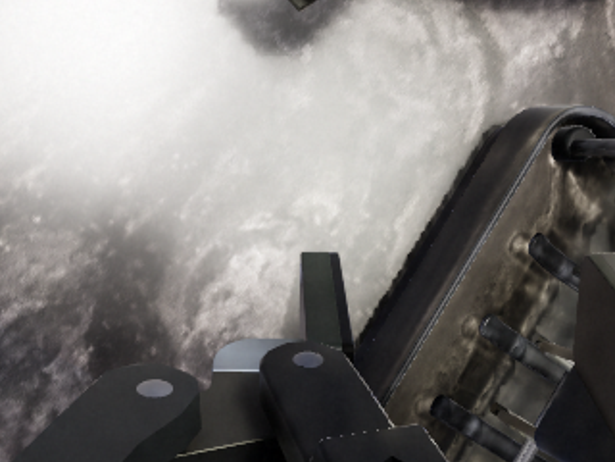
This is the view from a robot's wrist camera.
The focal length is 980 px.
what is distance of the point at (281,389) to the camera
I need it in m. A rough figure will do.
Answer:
Approx. 0.11 m.
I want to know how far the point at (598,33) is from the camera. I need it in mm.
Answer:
Approx. 350 mm.
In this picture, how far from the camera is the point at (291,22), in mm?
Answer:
Approx. 320 mm.
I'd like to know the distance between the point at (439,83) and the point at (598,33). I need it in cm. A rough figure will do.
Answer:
Approx. 6 cm.
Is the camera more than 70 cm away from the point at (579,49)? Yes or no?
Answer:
No.
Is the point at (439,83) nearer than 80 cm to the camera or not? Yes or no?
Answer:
Yes.
